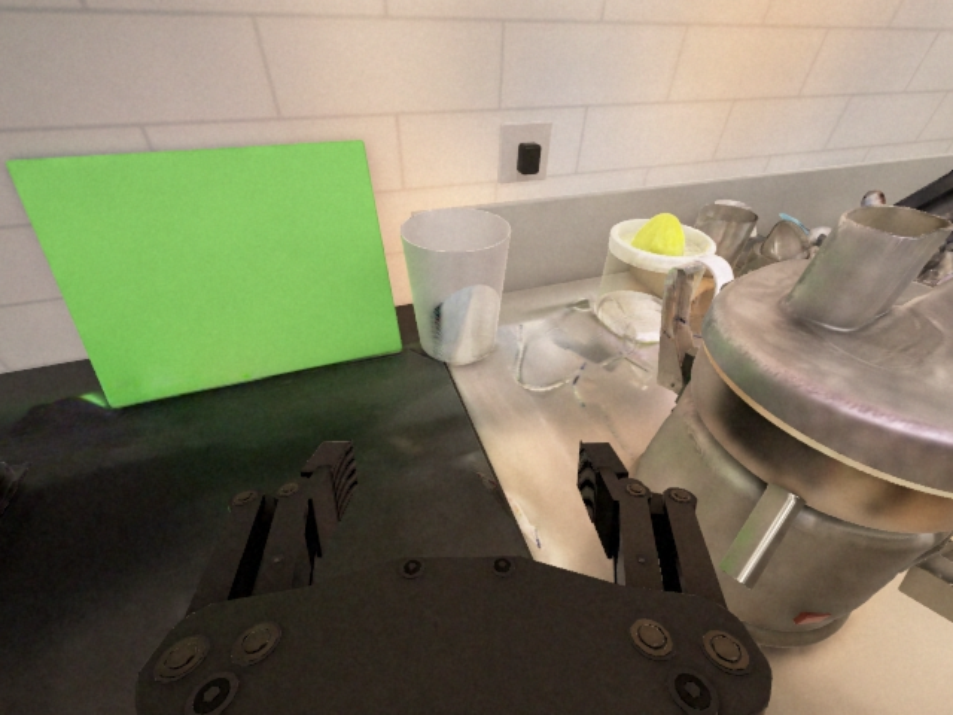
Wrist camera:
Could you tell me how long the translucent container located at <478, 240> is in the real world? Estimated 23.0 cm.
Am I right that the translucent container located at <478, 240> is wider than 30 cm? no
the silver metal lid located at <877, 407> or the metal juicer bowl located at <755, 444> nearer to camera The nearer one is the silver metal lid.
